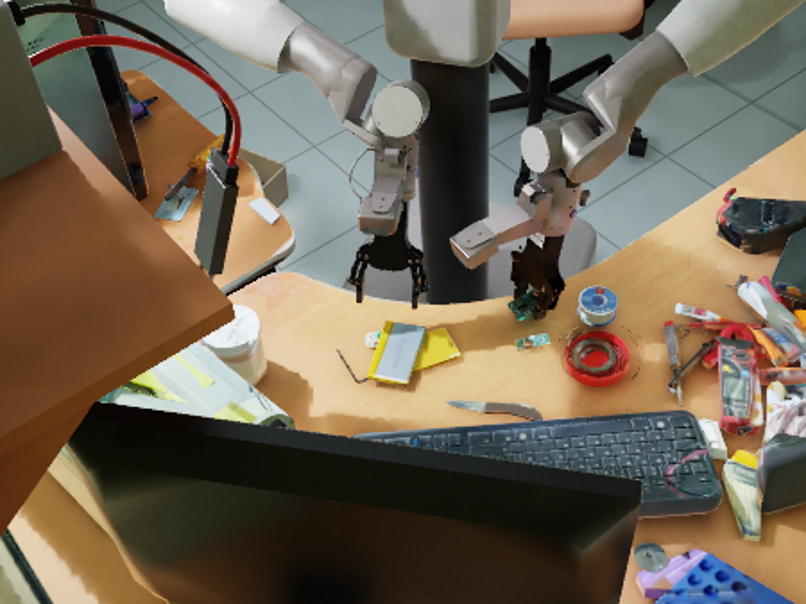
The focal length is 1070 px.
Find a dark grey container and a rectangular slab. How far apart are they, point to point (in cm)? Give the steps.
Dark grey container: at (790, 456), depth ≈ 122.2 cm
Rectangular slab: at (403, 343), depth ≈ 148.0 cm
Difference across the image ≈ 45.5 cm
Depth difference = 148.0 - 122.2 = 25.8 cm
Distance = √(difference across the image² + depth difference²) = √(45.5² + 25.8²) = 52.3 cm
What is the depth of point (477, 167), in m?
1.857
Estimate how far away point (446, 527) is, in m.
0.899
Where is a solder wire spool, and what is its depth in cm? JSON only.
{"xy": [595, 312], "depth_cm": 147.5}
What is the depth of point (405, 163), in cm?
136.8
